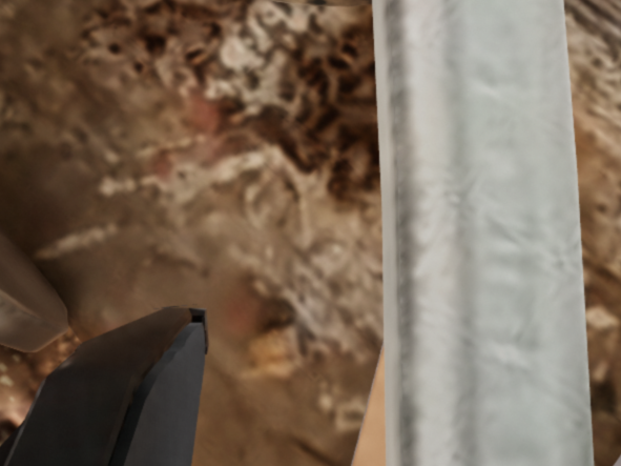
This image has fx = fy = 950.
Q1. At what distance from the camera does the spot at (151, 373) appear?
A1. Roughly 0.082 metres from the viewpoint.

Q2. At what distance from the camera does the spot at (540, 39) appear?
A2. Roughly 0.104 metres from the viewpoint.

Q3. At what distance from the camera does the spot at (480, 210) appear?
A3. Roughly 0.101 metres from the viewpoint.

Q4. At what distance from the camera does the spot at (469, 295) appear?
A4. Roughly 0.100 metres from the viewpoint.

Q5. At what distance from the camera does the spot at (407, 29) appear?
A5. Roughly 0.105 metres from the viewpoint.

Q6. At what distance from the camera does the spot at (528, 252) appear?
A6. Roughly 0.100 metres from the viewpoint.

